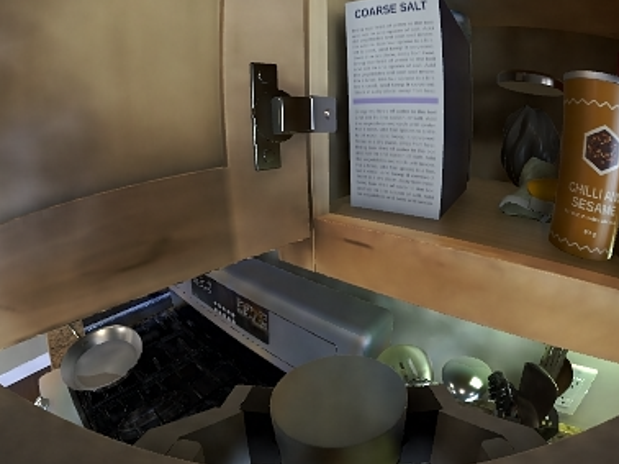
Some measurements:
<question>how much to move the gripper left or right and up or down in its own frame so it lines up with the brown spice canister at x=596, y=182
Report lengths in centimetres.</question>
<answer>It's 14.5 cm to the right and 8.3 cm up.</answer>
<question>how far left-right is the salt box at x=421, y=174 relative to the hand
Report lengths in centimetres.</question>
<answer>It's 5.8 cm to the right.</answer>
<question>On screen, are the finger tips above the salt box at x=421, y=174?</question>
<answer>No.</answer>
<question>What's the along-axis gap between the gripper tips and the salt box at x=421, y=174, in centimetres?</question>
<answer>The salt box at x=421, y=174 is 12.0 cm ahead.</answer>
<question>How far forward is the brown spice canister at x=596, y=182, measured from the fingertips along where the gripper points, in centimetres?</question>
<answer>That'd be 4.3 cm.</answer>
